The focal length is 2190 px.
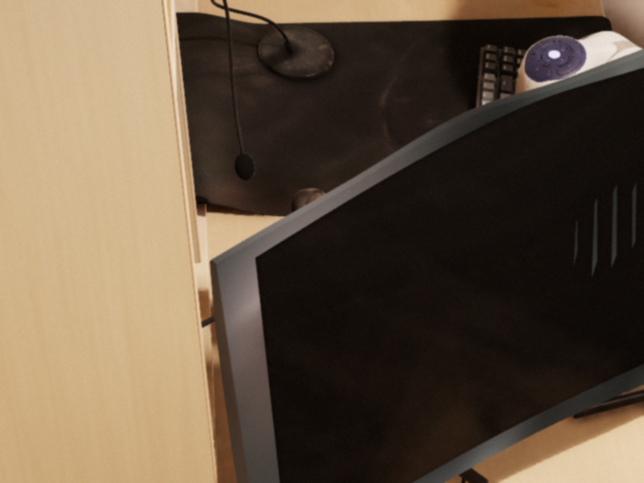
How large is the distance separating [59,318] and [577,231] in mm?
576

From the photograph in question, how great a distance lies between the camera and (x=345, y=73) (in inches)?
119.15

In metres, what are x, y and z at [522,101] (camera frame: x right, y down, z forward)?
(0.197, -0.138, 2.153)

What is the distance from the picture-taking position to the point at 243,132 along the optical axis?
9.609 feet

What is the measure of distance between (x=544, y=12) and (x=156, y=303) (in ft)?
4.19

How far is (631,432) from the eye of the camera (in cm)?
253.4

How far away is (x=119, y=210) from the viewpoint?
1.91m

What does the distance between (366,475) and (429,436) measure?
0.08m

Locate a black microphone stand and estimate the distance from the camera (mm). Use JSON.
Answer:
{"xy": [309, 53], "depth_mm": 3035}

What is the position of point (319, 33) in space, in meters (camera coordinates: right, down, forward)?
(-0.003, -0.294, 3.094)

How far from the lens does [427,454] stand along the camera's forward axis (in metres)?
2.30

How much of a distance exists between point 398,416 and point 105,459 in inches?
12.30

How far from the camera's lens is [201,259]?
2.73 metres

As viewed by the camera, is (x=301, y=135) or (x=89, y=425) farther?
(x=301, y=135)

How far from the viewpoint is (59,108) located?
71.97 inches

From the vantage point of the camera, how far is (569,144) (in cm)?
220.4

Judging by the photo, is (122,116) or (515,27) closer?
(122,116)

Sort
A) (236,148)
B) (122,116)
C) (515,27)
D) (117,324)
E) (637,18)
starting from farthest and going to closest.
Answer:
(637,18) → (515,27) → (236,148) → (117,324) → (122,116)
